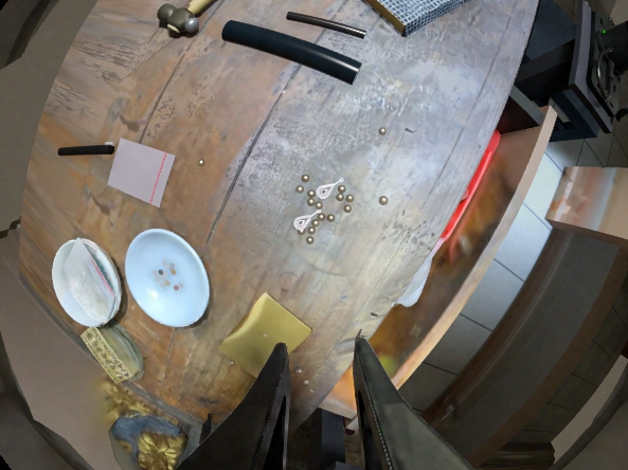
Which is nearer to the camera, would you say: pixel (379,447) or the brass dapping block located at (100,343)? pixel (379,447)
Distance between the wooden handled hammer located at (168,15) and the olive-yellow sheet located at (280,327) please about 319 mm
Compute the depth of pixel (231,12) in camera coordinates. about 184 mm
